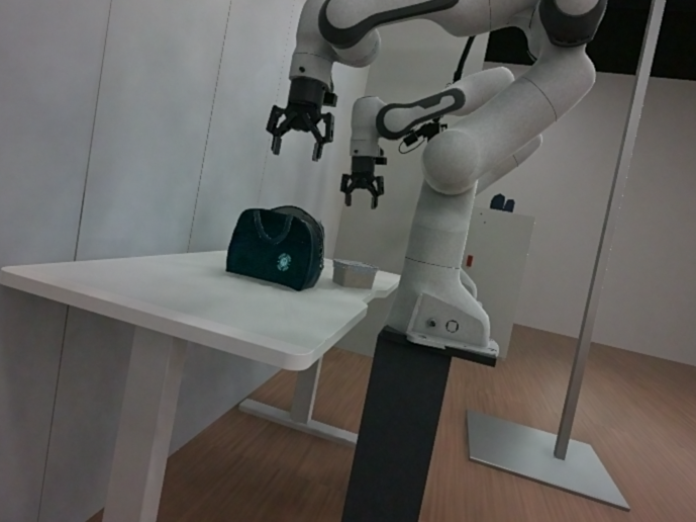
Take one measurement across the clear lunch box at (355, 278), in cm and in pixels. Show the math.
Actual size: about 12.3 cm
Endpoints: (332, 275), (373, 281)
Apparent size = sqrt((373 - 332)^2 + (281 - 275)^2) = 41 px
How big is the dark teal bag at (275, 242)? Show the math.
Actual size: about 24.5 cm
Endpoints: (233, 231), (324, 256)
Apparent size = sqrt((324 - 233)^2 + (256 - 231)^2) = 94 px
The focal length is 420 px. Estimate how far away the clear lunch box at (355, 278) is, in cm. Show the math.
Depth = focal length * actual size / apparent size = 420 * 12.3 / 41 = 126.0 cm
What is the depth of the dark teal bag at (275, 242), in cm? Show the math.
Depth = focal length * actual size / apparent size = 420 * 24.5 / 94 = 109.5 cm
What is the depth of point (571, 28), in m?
0.702
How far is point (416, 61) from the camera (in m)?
2.768
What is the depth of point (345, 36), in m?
0.773
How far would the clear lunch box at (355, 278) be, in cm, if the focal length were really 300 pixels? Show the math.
Depth = focal length * actual size / apparent size = 300 * 12.3 / 41 = 90.0 cm
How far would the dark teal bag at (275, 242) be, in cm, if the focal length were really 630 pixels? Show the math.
Depth = focal length * actual size / apparent size = 630 * 24.5 / 94 = 164.2 cm
